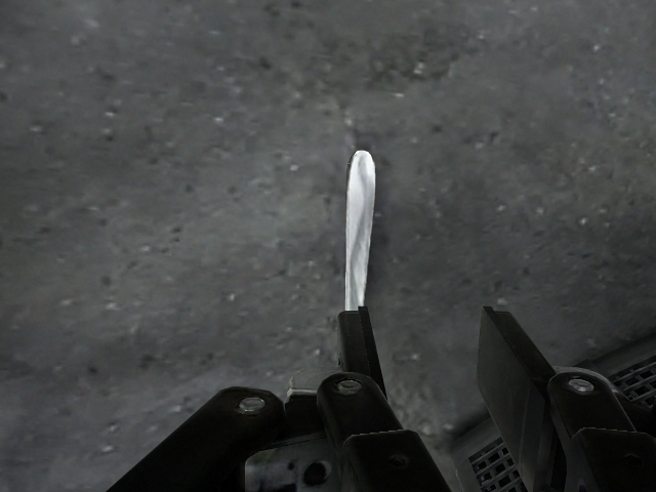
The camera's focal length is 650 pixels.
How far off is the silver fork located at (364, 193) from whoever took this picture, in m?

0.277

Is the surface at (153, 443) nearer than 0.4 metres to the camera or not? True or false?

true

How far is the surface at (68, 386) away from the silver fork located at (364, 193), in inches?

6.3

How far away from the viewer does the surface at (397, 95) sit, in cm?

26.9

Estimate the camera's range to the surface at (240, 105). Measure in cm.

26.7

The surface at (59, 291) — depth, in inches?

11.2

